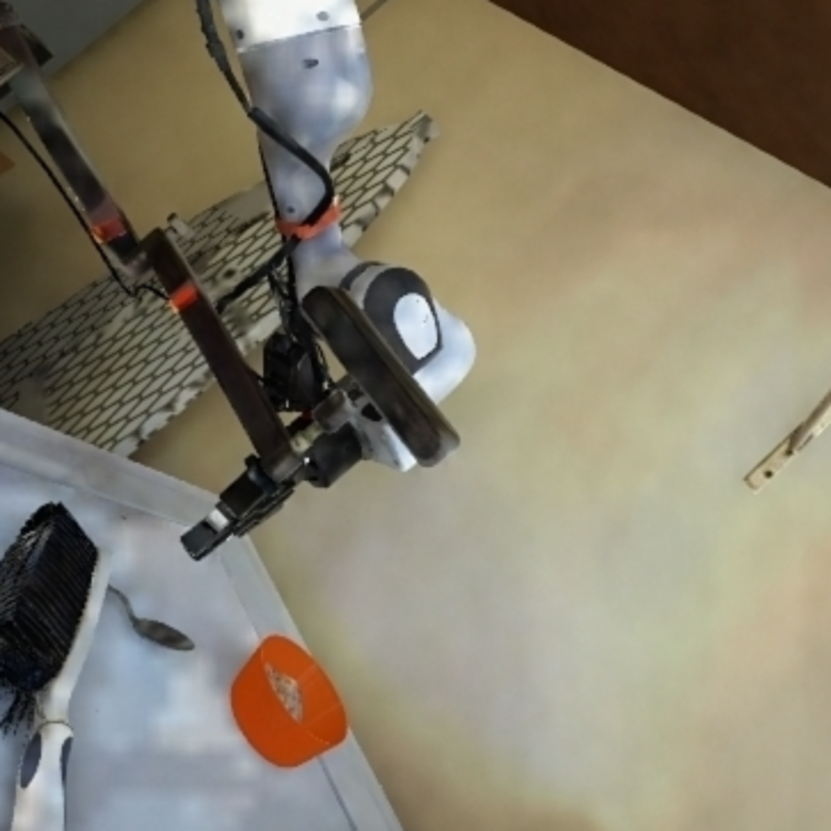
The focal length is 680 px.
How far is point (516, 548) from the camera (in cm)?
85.5
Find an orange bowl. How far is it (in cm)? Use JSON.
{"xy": [328, 710], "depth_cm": 67.6}
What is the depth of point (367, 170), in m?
1.174
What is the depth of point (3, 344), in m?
1.201
